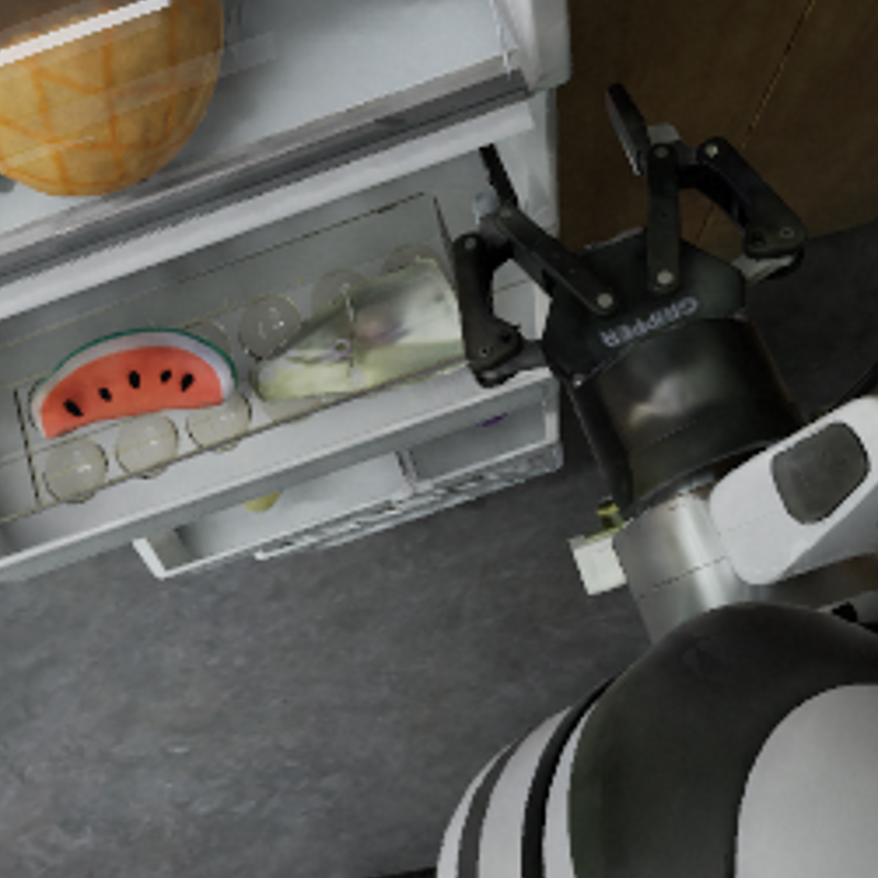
> Can you estimate how long the plush watermelon slice is?
Estimated 127 mm.
> Would the plush watermelon slice make it through a 100 mm-wide passage? (Y/N)
Y
